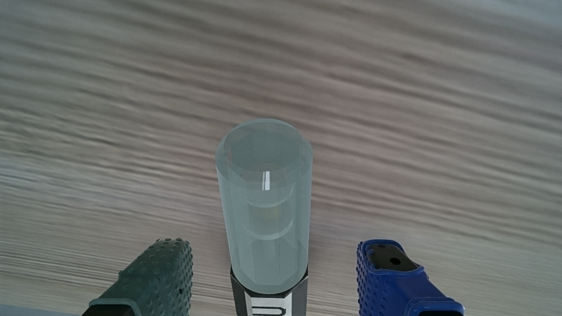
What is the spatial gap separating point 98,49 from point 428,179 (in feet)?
0.363

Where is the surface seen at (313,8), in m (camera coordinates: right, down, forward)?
(0.008, -0.037, 0.115)

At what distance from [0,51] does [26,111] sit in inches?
0.83

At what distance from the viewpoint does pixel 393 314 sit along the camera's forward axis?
0.366 feet

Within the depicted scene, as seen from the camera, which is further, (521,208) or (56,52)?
(521,208)

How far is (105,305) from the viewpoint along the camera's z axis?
0.101 m

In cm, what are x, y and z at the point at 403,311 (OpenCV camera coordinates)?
(2.8, 3.6, 10.7)

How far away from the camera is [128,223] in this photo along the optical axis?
180mm

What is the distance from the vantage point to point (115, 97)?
0.137m

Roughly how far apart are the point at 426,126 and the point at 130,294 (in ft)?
0.312

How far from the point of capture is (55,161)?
0.157 metres

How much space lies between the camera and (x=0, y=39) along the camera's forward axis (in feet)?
0.409

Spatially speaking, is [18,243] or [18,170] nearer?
[18,170]

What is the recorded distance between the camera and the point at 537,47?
120 mm

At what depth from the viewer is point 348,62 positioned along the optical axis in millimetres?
125

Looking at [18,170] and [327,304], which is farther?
[327,304]
